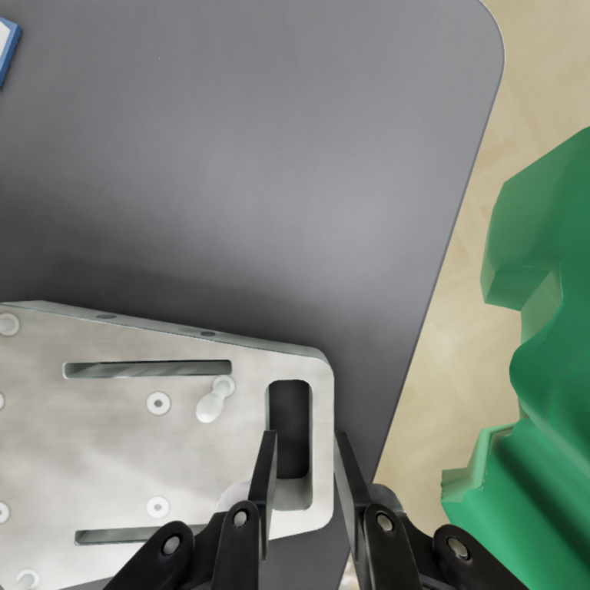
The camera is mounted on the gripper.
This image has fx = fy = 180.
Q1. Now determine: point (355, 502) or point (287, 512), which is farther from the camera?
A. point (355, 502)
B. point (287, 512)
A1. B

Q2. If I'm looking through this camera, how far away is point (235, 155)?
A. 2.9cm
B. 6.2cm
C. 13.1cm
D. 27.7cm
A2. C

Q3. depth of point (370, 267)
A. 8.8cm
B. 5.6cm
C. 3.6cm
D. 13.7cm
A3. D

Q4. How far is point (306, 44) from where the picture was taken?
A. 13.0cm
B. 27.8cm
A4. A

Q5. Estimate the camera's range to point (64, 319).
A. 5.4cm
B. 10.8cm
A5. B

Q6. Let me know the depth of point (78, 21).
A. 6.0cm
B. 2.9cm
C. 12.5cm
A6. C

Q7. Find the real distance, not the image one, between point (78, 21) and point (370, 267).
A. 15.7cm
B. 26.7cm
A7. B

